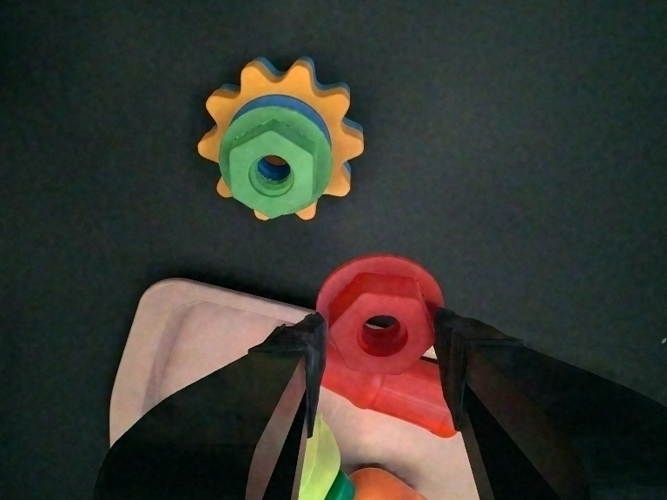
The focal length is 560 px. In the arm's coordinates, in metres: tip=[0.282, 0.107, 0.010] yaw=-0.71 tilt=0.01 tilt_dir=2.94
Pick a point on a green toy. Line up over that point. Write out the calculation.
Green toy: at (285, 194)
Spot straight below the gripper: (369, 201)
Gap right in the image ≈ -0.026 m
Gap up in the image ≈ 0.023 m
Image right, in the arm's axes = (cos(yaw), sin(yaw)) = (cos(-0.71), sin(-0.71)) = (0.758, -0.652)
Image up, in the arm's axes = (-sin(yaw), cos(yaw)) = (0.652, 0.758)
Move = gap right × image right + gap up × image up = -0.026 × (0.758, -0.652) + 0.023 × (0.652, 0.758) = (-0.005, 0.034) m
Goal = tip + move = (0.282, 0.107) + (-0.005, 0.034) = (0.277, 0.141) m
Length of the move = √((-0.005)² + 0.034²) = 0.034 m
Lined up before moving (within 0.02 m)? 0.034 ≥ 0.02, so no
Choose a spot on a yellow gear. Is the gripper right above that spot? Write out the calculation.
Yellow gear: at (330, 111)
Spot straight below the gripper: (369, 201)
Gap right in the image ≈ -0.013 m
Gap up in the image ≈ 0.039 m
Image right, in the arm's axes = (cos(yaw), sin(yaw)) = (cos(-0.71), sin(-0.71)) = (0.758, -0.652)
Image up, in the arm's axes = (-sin(yaw), cos(yaw)) = (0.652, 0.758)
Move = gap right × image right + gap up × image up = -0.013 × (0.758, -0.652) + 0.039 × (0.652, 0.758) = (0.016, 0.038) m
Goal = tip + move = (0.282, 0.107) + (0.016, 0.038) = (0.298, 0.145) m
Length of the move = √(0.016² + 0.038²) = 0.041 m
Lined up (within 0.02 m)? 0.041 ≥ 0.02, so no
